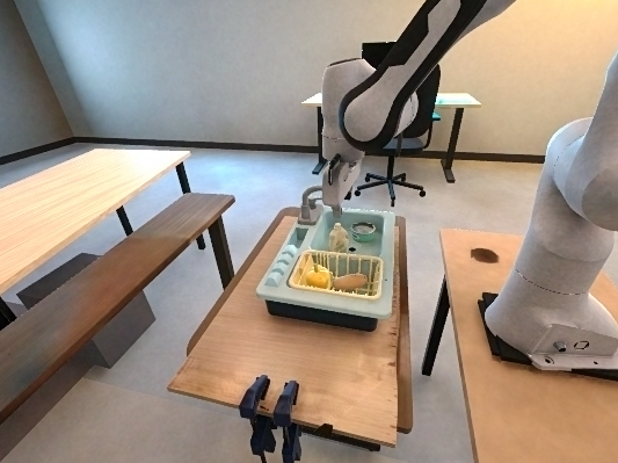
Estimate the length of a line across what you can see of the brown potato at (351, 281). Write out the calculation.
Physical span ≈ 7.4 cm
Opposite edges: (332, 283), (367, 280)
Span in pixels = √((367 - 332)² + (283 - 280)²) = 35 px
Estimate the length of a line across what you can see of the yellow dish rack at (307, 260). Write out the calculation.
Physical span ≈ 18.2 cm
Opposite edges: (293, 270), (381, 279)
Span in pixels = √((381 - 293)² + (279 - 270)²) = 88 px
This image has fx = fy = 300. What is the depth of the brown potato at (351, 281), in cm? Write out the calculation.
Distance from the camera = focal length × physical span / span in pixels = 300 × 7.4 / 35 = 63.4 cm
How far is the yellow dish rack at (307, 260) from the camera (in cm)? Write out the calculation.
Distance from the camera = focal length × physical span / span in pixels = 300 × 18.2 / 88 = 62.0 cm
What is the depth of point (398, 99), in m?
0.424
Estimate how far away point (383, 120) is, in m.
0.439
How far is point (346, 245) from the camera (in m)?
0.761
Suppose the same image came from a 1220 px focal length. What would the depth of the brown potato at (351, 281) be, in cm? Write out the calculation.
Distance from the camera = focal length × physical span / span in pixels = 1220 × 7.4 / 35 = 257.9 cm
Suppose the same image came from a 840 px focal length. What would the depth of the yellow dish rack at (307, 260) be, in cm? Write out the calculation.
Distance from the camera = focal length × physical span / span in pixels = 840 × 18.2 / 88 = 173.7 cm
